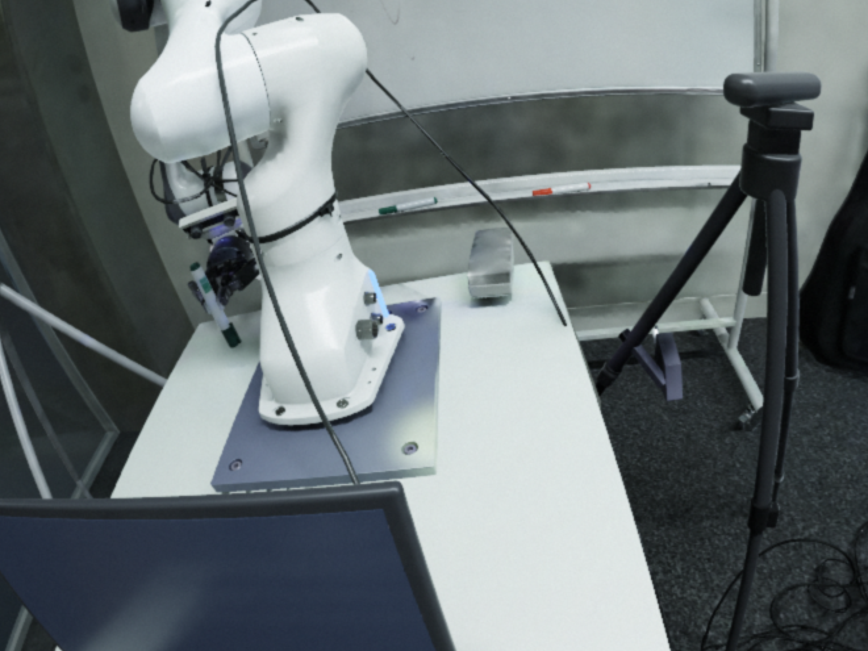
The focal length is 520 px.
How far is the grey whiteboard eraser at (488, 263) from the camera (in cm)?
70.9
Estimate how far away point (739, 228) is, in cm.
154.3
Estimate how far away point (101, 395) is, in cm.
155.0
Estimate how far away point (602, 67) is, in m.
0.972
